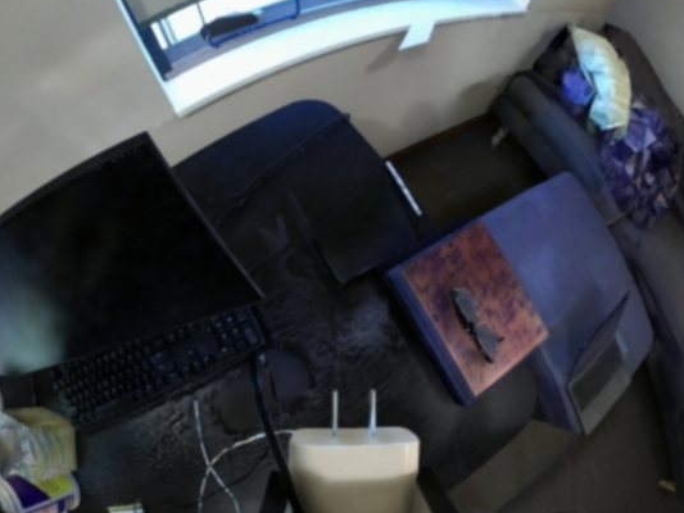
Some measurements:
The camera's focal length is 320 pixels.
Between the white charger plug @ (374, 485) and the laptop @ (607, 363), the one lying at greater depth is the laptop.
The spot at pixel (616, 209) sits 955 millimetres from the camera.
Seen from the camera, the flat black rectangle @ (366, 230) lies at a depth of 531 millimetres.
